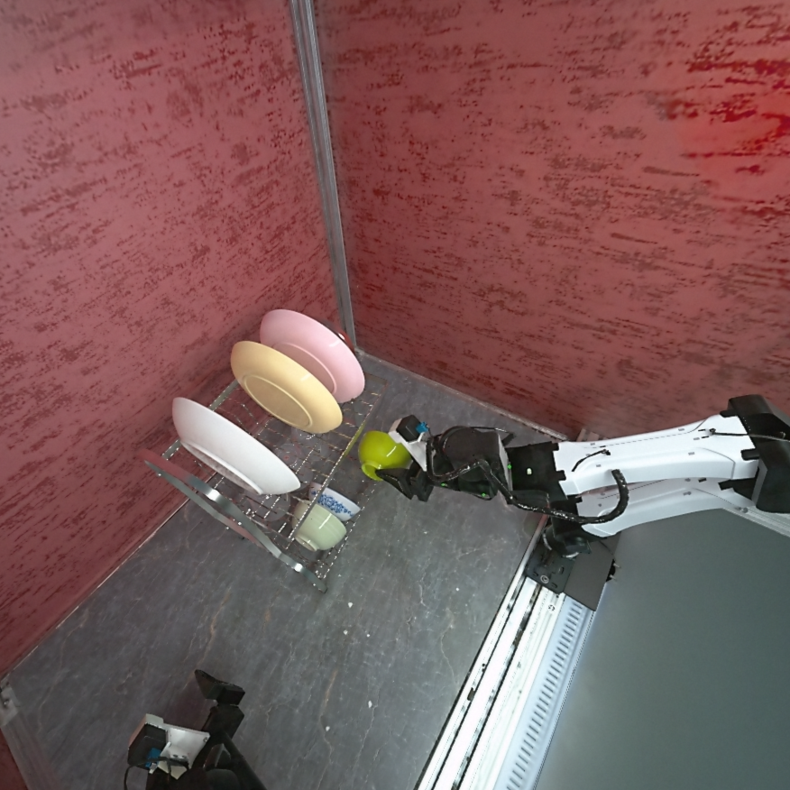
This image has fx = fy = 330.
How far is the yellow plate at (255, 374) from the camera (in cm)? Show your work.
True size ≈ 18.4 cm
Opposite edges: (231, 351), (337, 426)
Size in pixels = √((337 − 231)² + (426 − 351)²) = 130 px
Depth = focal length × true size / size in pixels = 330 × 18.4 / 130 = 46.7 cm
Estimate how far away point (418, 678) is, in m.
0.589
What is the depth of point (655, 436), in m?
0.404
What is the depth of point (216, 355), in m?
0.745
